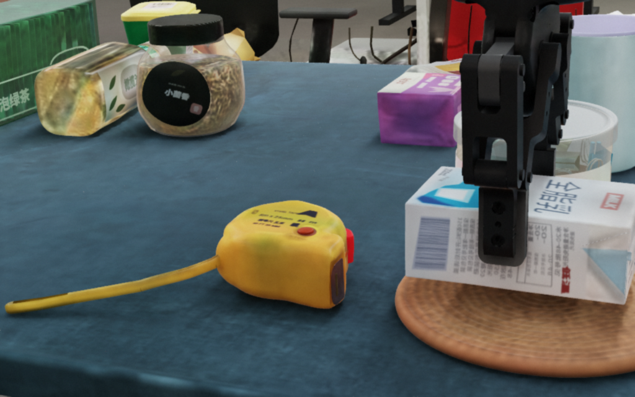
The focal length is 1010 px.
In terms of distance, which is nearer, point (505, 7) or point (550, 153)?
point (505, 7)

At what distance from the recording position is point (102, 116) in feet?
2.926

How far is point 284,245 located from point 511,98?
161 mm

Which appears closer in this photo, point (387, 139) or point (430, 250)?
point (430, 250)

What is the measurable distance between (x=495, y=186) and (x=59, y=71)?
21.35 inches

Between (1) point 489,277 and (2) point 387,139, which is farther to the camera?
(2) point 387,139

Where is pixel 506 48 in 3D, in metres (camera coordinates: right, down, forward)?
(0.082, -0.065, 0.436)

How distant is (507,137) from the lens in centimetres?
42.9

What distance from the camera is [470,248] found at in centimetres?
48.8

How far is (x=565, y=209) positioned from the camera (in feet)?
1.570

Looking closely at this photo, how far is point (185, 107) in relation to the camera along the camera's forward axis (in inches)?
33.63

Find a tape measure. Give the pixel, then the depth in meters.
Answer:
(318, 259), 0.521 meters

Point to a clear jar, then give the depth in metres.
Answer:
(183, 85), 0.848 metres

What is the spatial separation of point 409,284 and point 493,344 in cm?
8.0

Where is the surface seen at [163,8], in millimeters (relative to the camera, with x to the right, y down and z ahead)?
(-170, -209, 1114)

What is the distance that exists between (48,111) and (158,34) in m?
0.128

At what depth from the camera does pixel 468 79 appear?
425 mm

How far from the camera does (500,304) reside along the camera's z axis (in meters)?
0.511

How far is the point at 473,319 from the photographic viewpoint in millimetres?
497
